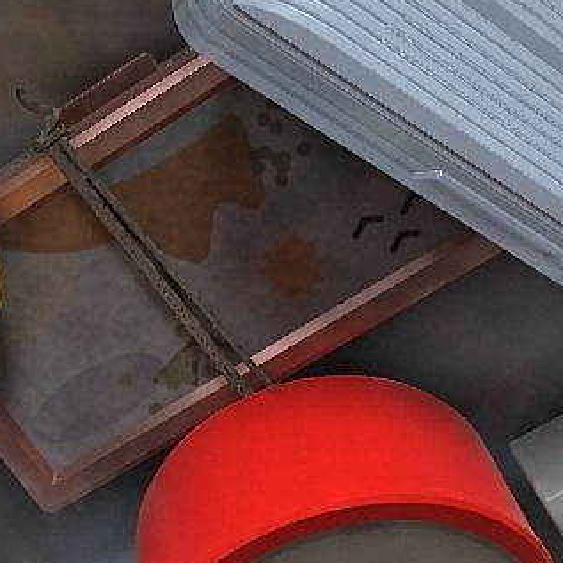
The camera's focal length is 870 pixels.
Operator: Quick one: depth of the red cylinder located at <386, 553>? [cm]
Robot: Roughly 9.6cm
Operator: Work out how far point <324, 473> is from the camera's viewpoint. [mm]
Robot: Roughly 95mm
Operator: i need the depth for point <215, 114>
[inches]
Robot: Roughly 4.1in
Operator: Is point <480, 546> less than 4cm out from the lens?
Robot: Nope
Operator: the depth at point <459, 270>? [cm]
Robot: Roughly 10.8cm
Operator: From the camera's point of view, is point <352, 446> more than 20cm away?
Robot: Nope
